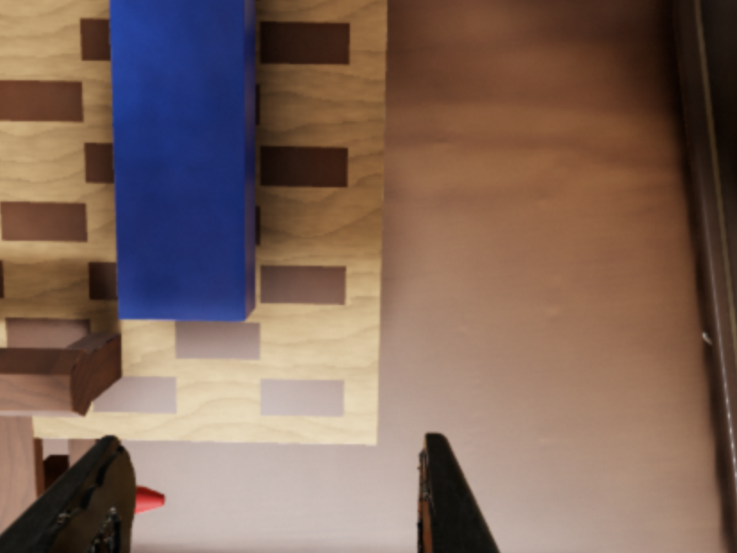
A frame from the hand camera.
So which is further, pixel x=152, y=168 or pixel x=720, y=132? Reply in plain English.
Answer:
Between pixel x=152, y=168 and pixel x=720, y=132, the greater distance from the camera belongs to pixel x=720, y=132.
Depth estimate for pixel x=728, y=40, please. Reply in plain English.
Answer:
The range from the camera to pixel x=728, y=40 is 23.5 cm.
How far from the camera would you say pixel x=81, y=363 is? Reply in plain English.
Answer:
In this image, the depth of pixel x=81, y=363 is roughly 15.1 cm.
Give me the range from the camera to pixel x=323, y=197. Reply in plain English.
Answer:
Pixel x=323, y=197 lies at roughly 17.1 cm from the camera.
